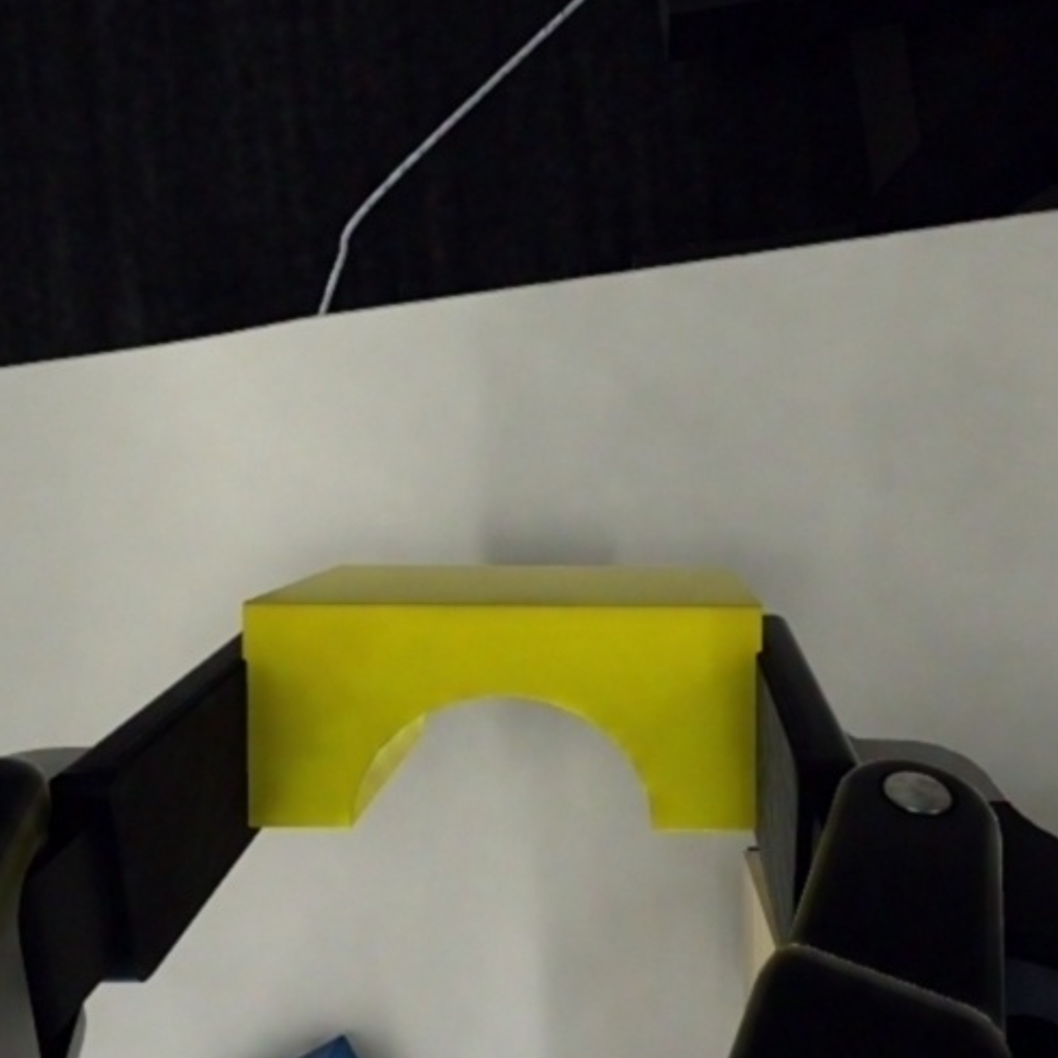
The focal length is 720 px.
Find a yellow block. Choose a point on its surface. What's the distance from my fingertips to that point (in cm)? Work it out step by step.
Where the fingertips would meet: pixel (528, 663), depth ≈ 10.7 cm
Yellow block: pixel (668, 683), depth ≈ 8.5 cm
Forward = object depth - fingertip depth = 8.5 - 10.7 = -2.2 cm
Right of the fingertips ≈ 2.0 cm
Down from the fingertips ≈ -0.4 cm
Total distance = √(forward² + right² + down²) = √((-2.2)² + 2.0² + (-0.4)²) = 3.0 cm
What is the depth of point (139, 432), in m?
0.14
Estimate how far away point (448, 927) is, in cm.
14.5
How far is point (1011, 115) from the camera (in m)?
0.48
